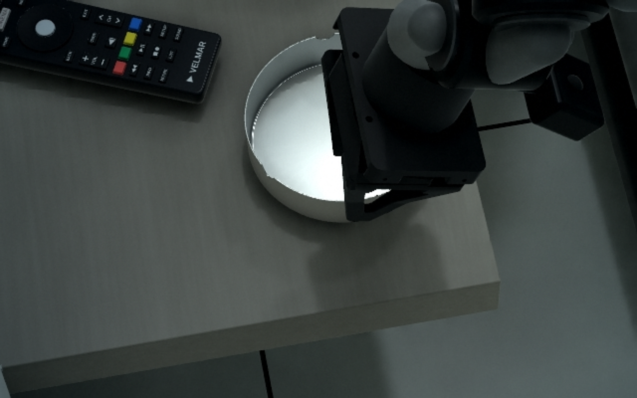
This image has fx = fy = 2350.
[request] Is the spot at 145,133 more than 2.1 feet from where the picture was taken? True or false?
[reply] true
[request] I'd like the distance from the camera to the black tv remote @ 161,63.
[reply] 4.6 feet
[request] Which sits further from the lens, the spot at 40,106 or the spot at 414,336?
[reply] the spot at 414,336
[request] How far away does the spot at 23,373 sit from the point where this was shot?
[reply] 4.4 feet
